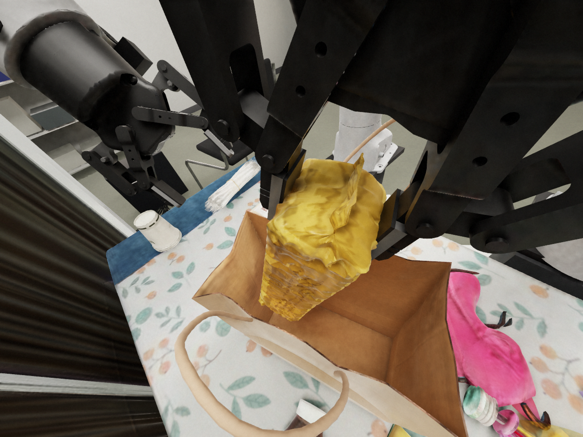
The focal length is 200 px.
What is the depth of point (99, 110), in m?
0.198
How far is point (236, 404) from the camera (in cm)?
32.1
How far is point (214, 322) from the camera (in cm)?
40.9
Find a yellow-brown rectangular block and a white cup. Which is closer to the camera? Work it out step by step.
Yellow-brown rectangular block: pixel (350, 200), depth ≈ 7.4 cm
White cup: pixel (146, 224), depth ≈ 48.5 cm
Depths: 7.4 < 48.5
Closer to the camera: yellow-brown rectangular block
